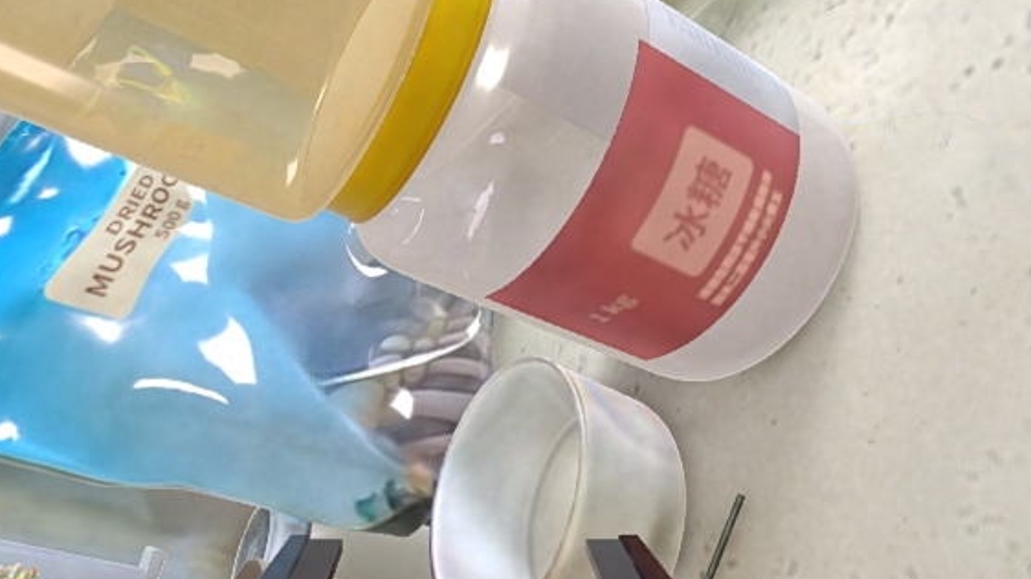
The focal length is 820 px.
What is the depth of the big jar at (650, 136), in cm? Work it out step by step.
True span ≈ 12.5 cm
Endpoints: (556, 334), (703, 27)
Span in the image = √((703 − 556)² + (334 − 27)²) = 340 px
Distance = focal length × true span / span in the image = 820 × 12.5 / 340 = 30.1 cm
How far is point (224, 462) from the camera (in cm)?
41.3
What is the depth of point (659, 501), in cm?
33.1
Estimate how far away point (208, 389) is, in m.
0.407
